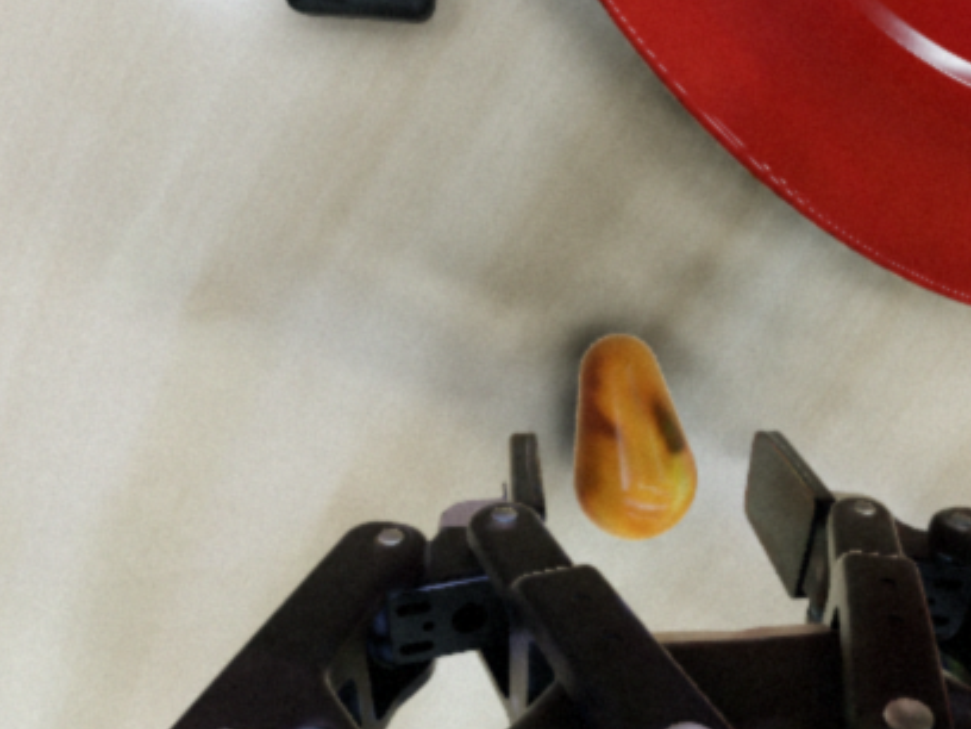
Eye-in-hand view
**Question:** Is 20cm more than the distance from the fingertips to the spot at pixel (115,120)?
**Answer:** Yes.

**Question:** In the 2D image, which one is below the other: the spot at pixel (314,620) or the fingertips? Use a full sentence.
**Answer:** In the 2D image, the spot at pixel (314,620) is below the fingertips.

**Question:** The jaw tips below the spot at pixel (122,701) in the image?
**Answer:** No.

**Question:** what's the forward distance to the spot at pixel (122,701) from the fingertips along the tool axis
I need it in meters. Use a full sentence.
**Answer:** For the fingertips to be even with the spot at pixel (122,701), the arm must advance 0.013m.

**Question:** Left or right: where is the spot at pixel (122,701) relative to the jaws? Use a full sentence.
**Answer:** Relative to my fingers, the spot at pixel (122,701) is on my left.

